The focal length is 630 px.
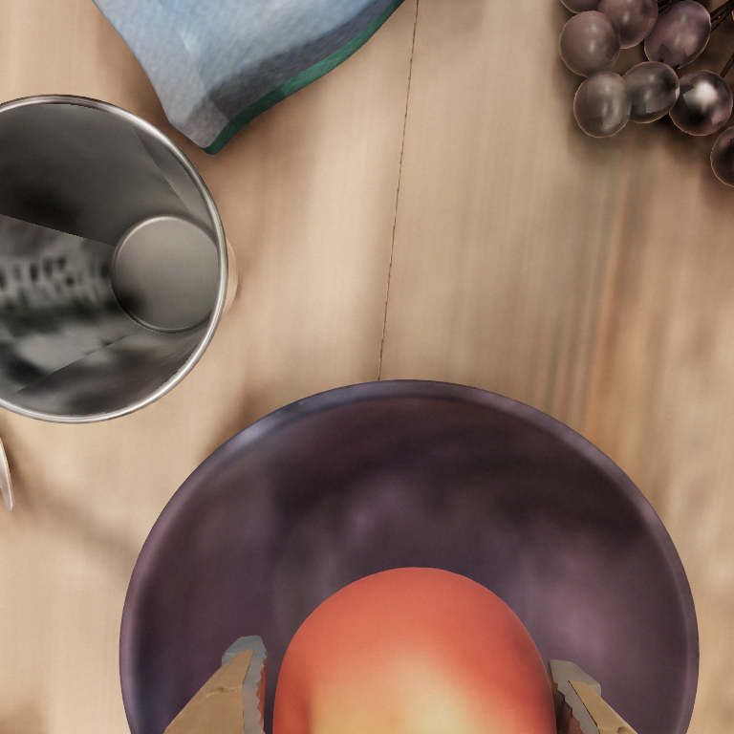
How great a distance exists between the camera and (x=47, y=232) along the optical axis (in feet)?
0.576

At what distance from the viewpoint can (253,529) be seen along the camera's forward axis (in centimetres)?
21.0

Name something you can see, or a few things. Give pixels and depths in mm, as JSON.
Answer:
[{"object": "dark purple grapes", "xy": [658, 85], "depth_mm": 189}]

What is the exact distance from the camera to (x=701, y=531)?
223mm

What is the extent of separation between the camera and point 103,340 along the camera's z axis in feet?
0.617

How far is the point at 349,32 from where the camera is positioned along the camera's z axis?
0.607 ft

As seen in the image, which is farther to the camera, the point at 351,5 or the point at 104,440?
the point at 104,440

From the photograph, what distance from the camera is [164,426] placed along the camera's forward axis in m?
0.220

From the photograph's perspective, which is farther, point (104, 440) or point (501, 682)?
point (104, 440)

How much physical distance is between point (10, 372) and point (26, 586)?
11.6 cm

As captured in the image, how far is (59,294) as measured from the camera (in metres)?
0.183

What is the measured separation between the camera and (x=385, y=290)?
0.702 feet

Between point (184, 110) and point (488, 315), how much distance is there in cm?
11.4

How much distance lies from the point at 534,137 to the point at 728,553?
0.161m

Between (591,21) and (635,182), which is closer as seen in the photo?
(591,21)

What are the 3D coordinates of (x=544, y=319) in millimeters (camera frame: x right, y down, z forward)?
(60, -16, 215)

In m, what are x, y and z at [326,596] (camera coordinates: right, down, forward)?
(-0.014, 0.081, 0.221)

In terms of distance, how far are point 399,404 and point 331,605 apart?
0.056 metres
